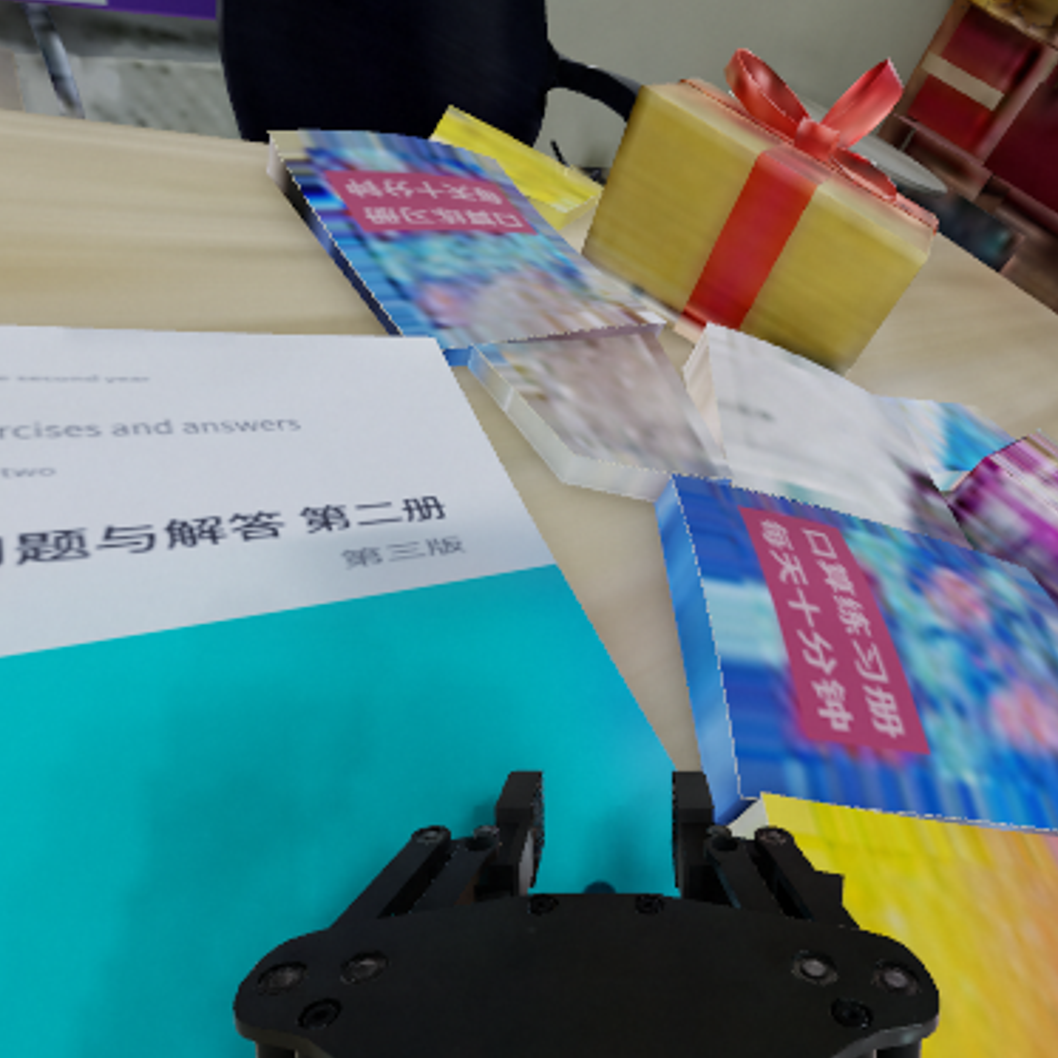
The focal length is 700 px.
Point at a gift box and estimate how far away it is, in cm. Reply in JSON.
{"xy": [730, 214], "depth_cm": 42.5}
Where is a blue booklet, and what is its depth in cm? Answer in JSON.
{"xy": [809, 704], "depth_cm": 24.7}
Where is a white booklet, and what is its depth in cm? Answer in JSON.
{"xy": [835, 463], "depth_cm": 38.2}
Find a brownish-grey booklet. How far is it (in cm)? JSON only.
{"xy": [582, 395], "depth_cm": 34.5}
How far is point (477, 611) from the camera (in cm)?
22.6
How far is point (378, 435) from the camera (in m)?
0.261
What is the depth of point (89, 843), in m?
0.146
